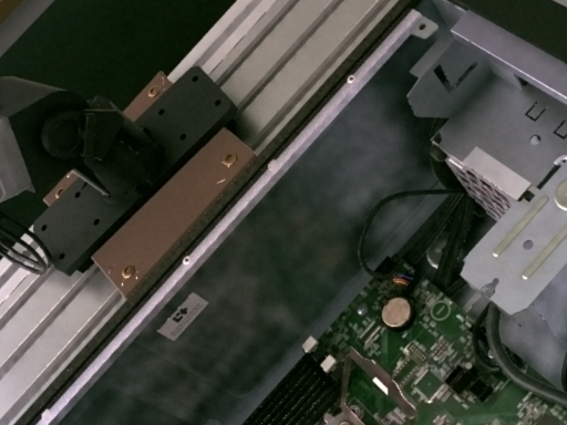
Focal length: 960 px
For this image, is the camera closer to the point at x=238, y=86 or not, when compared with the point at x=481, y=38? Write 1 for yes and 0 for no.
0
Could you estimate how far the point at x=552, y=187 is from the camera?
52.2 cm
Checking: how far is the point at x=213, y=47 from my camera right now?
87.6 cm
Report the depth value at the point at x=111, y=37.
228.9 cm
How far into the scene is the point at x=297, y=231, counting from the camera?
58.6 cm
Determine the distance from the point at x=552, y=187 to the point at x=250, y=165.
16.7 cm
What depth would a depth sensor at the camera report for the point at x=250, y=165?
54.1 cm
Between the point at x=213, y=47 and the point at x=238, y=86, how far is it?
7.0 cm
